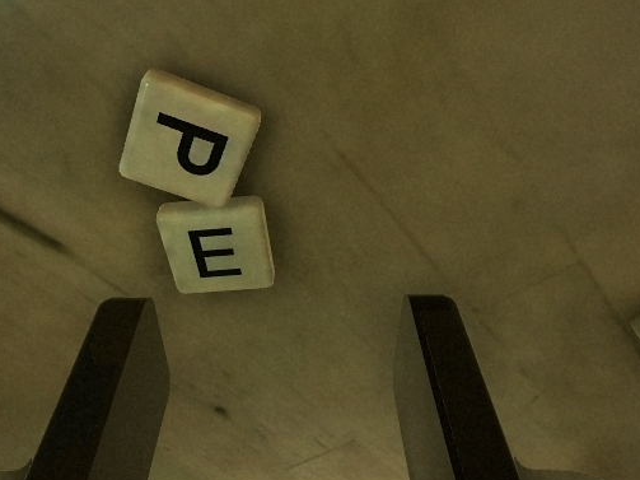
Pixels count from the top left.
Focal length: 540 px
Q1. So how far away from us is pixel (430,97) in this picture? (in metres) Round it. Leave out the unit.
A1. 0.09

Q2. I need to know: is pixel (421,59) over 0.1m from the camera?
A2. No.

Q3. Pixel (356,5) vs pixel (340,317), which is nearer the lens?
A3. pixel (356,5)

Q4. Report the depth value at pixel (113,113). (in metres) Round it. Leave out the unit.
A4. 0.09

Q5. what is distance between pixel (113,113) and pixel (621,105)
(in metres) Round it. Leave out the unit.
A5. 0.08

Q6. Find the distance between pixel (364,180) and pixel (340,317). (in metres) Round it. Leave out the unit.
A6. 0.03

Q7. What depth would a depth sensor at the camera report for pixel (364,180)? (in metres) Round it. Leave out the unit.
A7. 0.10

